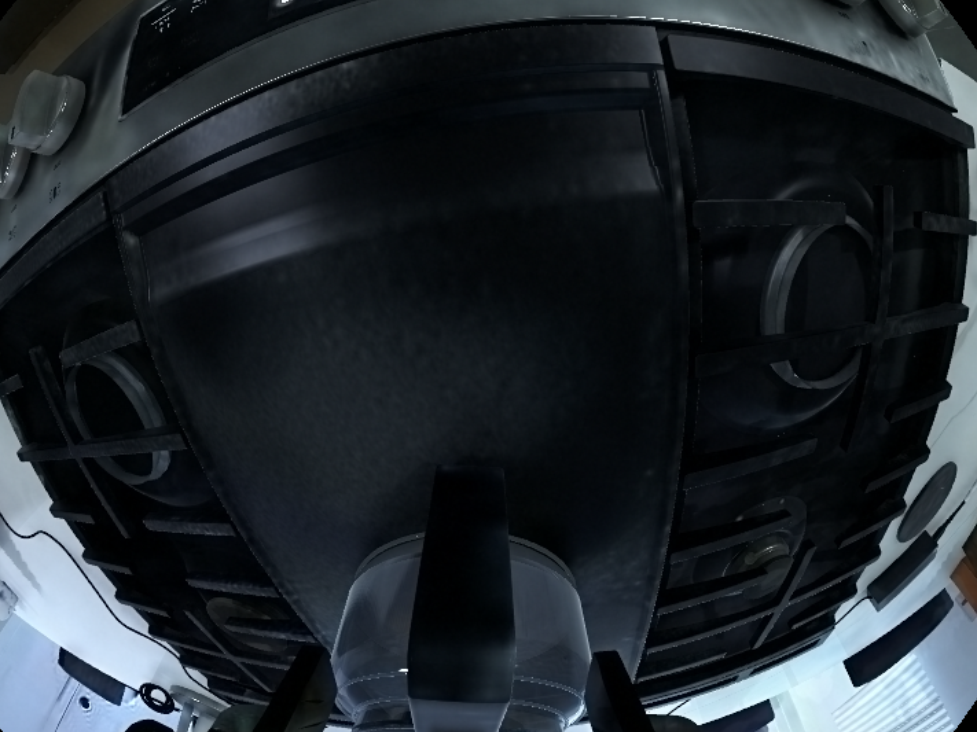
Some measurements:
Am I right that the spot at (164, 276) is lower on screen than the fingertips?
No.

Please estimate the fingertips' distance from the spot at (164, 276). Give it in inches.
It's 7.4 inches.

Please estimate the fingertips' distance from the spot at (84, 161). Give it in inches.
It's 11.3 inches.

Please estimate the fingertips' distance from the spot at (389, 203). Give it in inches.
It's 5.9 inches.

